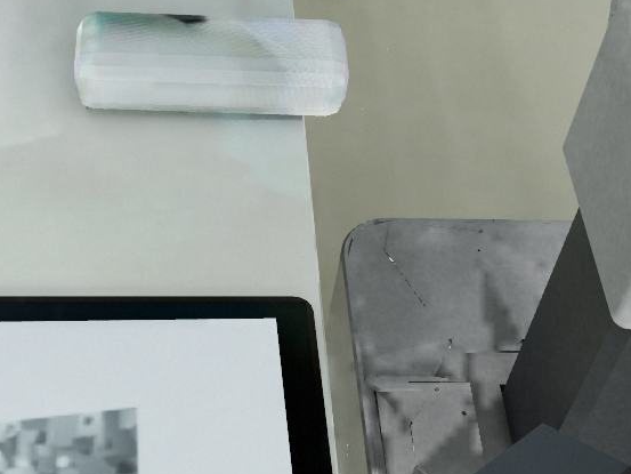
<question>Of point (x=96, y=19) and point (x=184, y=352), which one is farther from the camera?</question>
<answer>The farther one is point (x=96, y=19).</answer>
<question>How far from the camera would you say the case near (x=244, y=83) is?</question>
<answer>Estimated at 59.0 centimeters.</answer>
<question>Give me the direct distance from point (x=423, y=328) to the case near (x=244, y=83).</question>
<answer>Approximately 58.8 centimeters.</answer>
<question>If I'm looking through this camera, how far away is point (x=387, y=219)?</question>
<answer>Roughly 122.1 centimeters.</answer>
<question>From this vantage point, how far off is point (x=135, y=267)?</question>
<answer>Looks like 54.3 centimeters.</answer>
